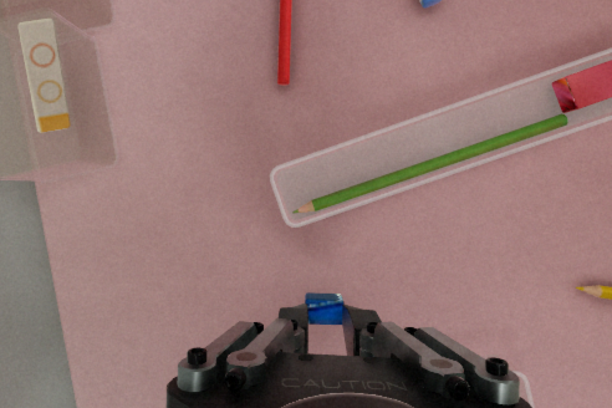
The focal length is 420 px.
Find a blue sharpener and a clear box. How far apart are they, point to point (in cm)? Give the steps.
Blue sharpener: pixel (329, 314), depth ≈ 21.6 cm
Clear box: pixel (41, 98), depth ≈ 23.2 cm
Gap across the image ≈ 19.2 cm
Depth gap = 23.2 - 21.6 = 1.6 cm
Total distance = √(gap across the image² + depth gap²) = √(19.2² + 1.6²) = 19.3 cm
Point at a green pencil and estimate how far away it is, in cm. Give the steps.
Location: (491, 146)
Edge pixels: (292, 213), (567, 118)
Apparent size = √((567 - 292)² + (213 - 118)²) = 291 px
Actual size ≈ 17.1 cm
Depth = focal length × actual size / apparent size = 420 × 17.1 / 291 = 24.7 cm
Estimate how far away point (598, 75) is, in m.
0.240
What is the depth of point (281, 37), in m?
0.263
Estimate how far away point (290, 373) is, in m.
0.119
